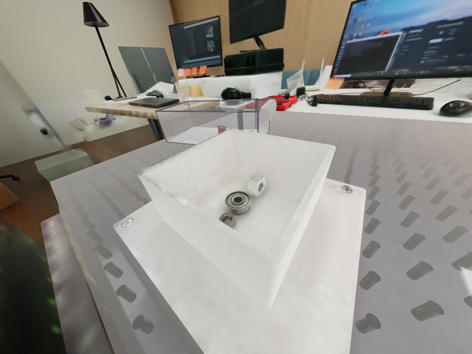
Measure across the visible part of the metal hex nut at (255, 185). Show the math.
True span: about 2.1 cm
Opposite edges: (252, 194), (260, 175)
Span in pixels = sqrt((260 - 252)^2 + (194 - 175)^2) = 21 px
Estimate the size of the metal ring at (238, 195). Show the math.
True span: about 2.3 cm
Opposite edges: (225, 203), (251, 203)
Span in pixels = 251 - 225 = 26 px
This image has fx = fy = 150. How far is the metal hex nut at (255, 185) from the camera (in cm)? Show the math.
Distance from the camera = focal length * true span / span in pixels = 150 * 2.1 / 21 = 15.0 cm
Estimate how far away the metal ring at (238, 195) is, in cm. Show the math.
Distance from the camera = focal length * true span / span in pixels = 150 * 2.3 / 26 = 13.3 cm
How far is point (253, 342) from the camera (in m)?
0.070
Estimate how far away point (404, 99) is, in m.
0.629
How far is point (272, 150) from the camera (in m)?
0.149
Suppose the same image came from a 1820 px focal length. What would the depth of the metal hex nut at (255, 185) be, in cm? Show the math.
Distance from the camera = focal length * true span / span in pixels = 1820 * 2.1 / 21 = 182.0 cm
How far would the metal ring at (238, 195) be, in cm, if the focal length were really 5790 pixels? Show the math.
Distance from the camera = focal length * true span / span in pixels = 5790 * 2.3 / 26 = 512.2 cm
